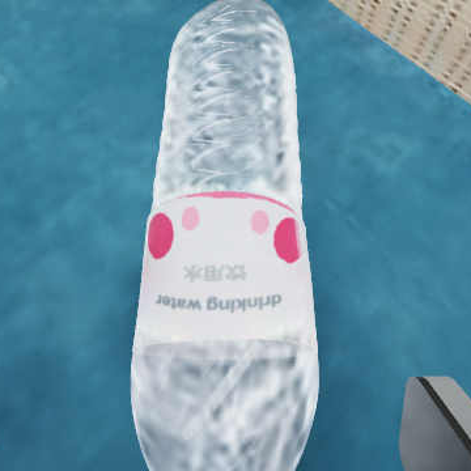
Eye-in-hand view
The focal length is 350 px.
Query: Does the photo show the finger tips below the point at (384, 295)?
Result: Yes.
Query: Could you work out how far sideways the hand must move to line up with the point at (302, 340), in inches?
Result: 1.0 right
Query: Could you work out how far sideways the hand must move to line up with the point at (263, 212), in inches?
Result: 0.6 right
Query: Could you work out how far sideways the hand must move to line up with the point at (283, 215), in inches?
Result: 0.9 right
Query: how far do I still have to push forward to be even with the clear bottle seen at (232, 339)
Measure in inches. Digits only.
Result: 0.7
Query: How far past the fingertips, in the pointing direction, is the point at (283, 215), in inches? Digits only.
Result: 1.9
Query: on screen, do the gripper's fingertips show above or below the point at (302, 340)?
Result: Below.
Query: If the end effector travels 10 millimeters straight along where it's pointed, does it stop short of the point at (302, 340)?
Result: Yes.
